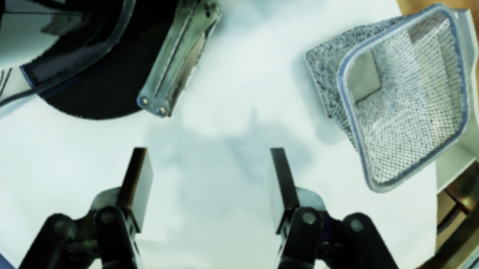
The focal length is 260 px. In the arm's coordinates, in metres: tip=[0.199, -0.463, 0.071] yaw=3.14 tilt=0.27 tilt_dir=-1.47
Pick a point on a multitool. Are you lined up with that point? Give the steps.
Multitool: pixel (185, 37)
Going straight down, the gripper lands at: (213, 98)
Gap right in the picture: about -0.019 m
Gap up in the picture: about 0.056 m
Picture right, in the arm's axes = (cos(yaw), sin(yaw)) = (cos(3.14), sin(3.14)) = (-1.000, 0.002)
Picture up, in the arm's axes = (-sin(yaw), cos(yaw)) = (-0.002, -1.000)
Move = gap right * picture right + gap up * picture up = -0.019 * (-1.000, 0.002) + 0.056 * (-0.002, -1.000) = (0.019, -0.056) m
New position = tip + move = (0.199, -0.463) + (0.019, -0.056) = (0.218, -0.519) m
Length of the move = sqrt(0.019^2 + (-0.056)^2) = 0.059 m
Lined up (within 0.02 m)? 0.059 >= 0.02, so no
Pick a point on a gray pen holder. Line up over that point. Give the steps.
Gray pen holder: pixel (346, 55)
Going straight down, the gripper lands at: (213, 98)
Gap right in the picture: about 0.068 m
Gap up in the picture: about 0.053 m
Picture right, in the arm's axes = (cos(yaw), sin(yaw)) = (cos(3.14), sin(3.14)) = (-1.000, 0.002)
Picture up, in the arm's axes = (-sin(yaw), cos(yaw)) = (-0.002, -1.000)
Move = gap right * picture right + gap up * picture up = 0.068 * (-1.000, 0.002) + 0.053 * (-0.002, -1.000) = (-0.068, -0.053) m
New position = tip + move = (0.199, -0.463) + (-0.068, -0.053) = (0.131, -0.516) m
Length of the move = sqrt((-0.068)^2 + (-0.053)^2) = 0.086 m
Lined up before moving (within 0.02 m)? 0.086 >= 0.02, so no
